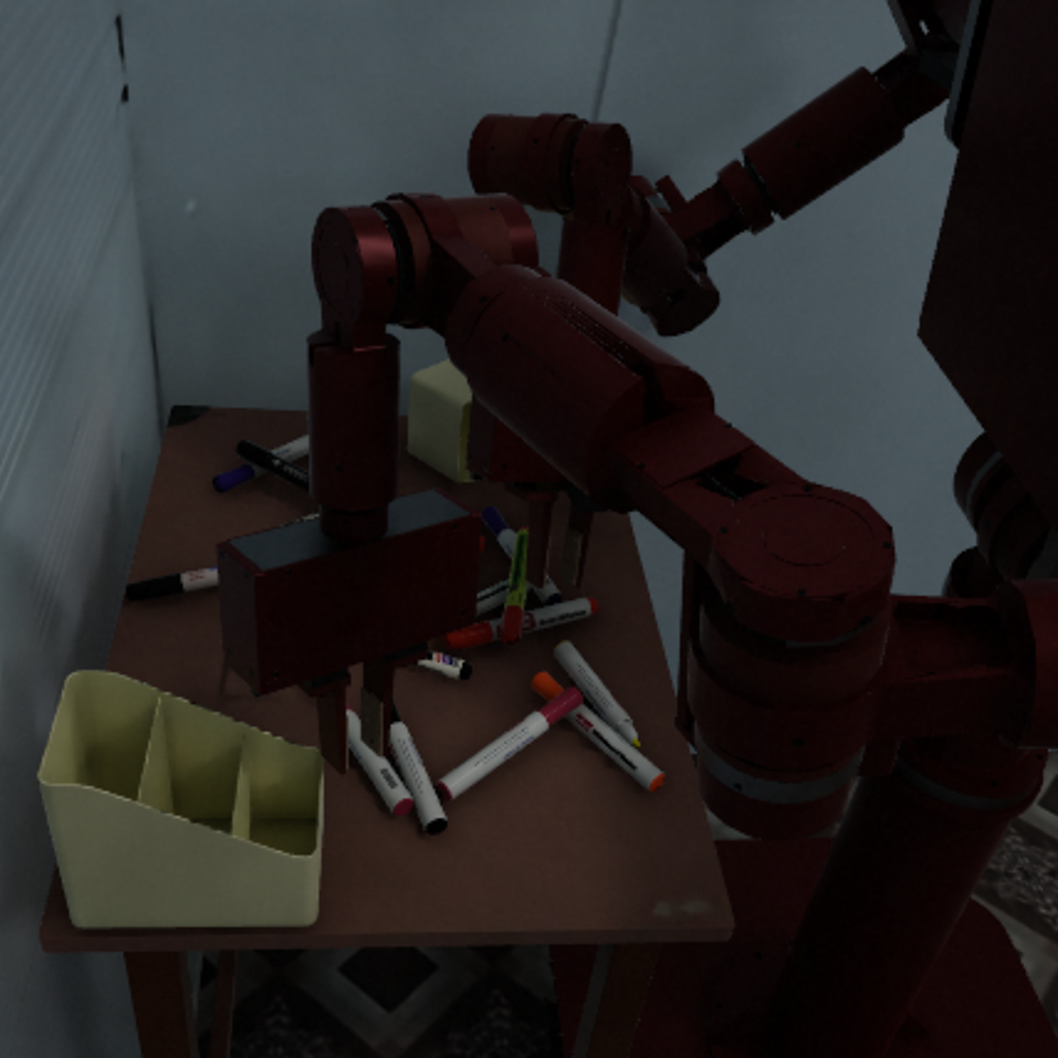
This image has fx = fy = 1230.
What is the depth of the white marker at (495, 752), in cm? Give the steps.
Actual size ≈ 9.5 cm
Edge pixels: (440, 794), (545, 716)
Size in pixels = √((545 − 440)² + (794 − 716)²) = 131 px
Depth = focal length × actual size ÷ size in pixels = 1230 × 9.5 ÷ 131 = 89.2 cm
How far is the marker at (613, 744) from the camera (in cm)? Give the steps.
Actual size ≈ 8.7 cm
Edge pixels: (573, 710), (660, 785)
Size in pixels = √((660 − 573)² + (785 − 710)²) = 115 px
Depth = focal length × actual size ÷ size in pixels = 1230 × 8.7 ÷ 115 = 93.1 cm
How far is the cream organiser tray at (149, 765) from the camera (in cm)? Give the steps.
Actual size ≈ 13.8 cm
Edge pixels: (180, 697), (180, 926)
Size in pixels = 926 − 697 = 229 px
Depth = focal length × actual size ÷ size in pixels = 1230 × 13.8 ÷ 229 = 74.1 cm
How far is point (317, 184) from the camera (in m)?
1.313
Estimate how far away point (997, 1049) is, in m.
1.361
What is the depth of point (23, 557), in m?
0.869
